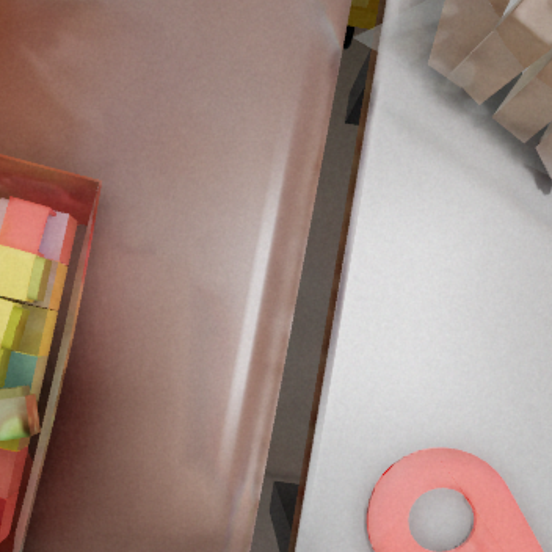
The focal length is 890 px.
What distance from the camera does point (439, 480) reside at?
304mm

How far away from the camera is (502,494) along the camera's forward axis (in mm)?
304

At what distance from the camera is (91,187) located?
0.267 metres

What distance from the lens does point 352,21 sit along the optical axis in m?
0.976

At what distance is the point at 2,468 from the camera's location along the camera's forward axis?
10.79 inches

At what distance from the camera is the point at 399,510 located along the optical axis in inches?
11.87

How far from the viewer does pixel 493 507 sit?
0.304m

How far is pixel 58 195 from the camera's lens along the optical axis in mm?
279
